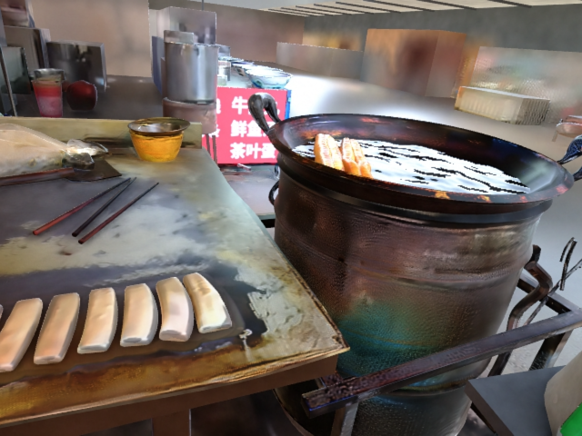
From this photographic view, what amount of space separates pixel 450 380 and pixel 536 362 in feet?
0.928

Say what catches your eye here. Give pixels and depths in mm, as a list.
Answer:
- chopstick (91, 200): 684 mm

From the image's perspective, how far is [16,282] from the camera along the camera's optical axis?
0.461 meters

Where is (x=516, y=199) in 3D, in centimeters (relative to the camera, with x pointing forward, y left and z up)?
(60.8, -34.8, 2.9)

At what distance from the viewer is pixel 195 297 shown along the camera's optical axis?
454 millimetres

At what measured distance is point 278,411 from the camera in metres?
1.258

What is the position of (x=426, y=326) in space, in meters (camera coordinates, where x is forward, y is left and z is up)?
(0.727, -0.250, -0.202)

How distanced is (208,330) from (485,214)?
0.477m

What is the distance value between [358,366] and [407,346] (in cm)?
11.4

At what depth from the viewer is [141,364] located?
1.210 feet

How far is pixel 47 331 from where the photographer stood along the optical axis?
38.2 centimetres

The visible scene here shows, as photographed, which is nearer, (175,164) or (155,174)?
(155,174)

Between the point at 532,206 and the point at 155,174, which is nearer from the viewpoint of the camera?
the point at 532,206

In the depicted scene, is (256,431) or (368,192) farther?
(256,431)

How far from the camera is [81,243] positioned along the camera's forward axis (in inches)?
21.87

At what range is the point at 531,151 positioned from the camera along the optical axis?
2.999 feet

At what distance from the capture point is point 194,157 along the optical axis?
3.274ft

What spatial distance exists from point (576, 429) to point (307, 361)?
22.0cm
